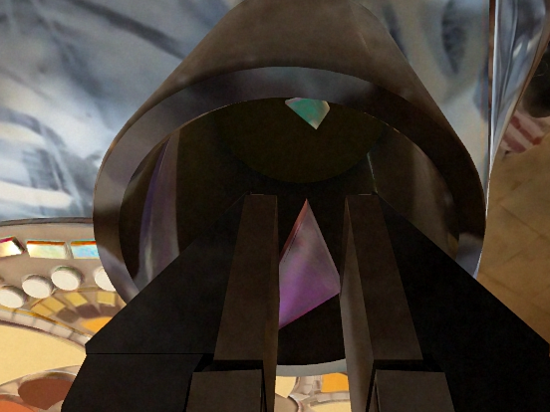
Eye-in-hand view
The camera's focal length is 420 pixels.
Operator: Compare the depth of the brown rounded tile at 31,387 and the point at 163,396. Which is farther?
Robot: brown rounded tile at 31,387
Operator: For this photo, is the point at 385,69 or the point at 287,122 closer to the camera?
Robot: point at 385,69
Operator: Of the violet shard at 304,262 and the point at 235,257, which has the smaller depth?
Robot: point at 235,257
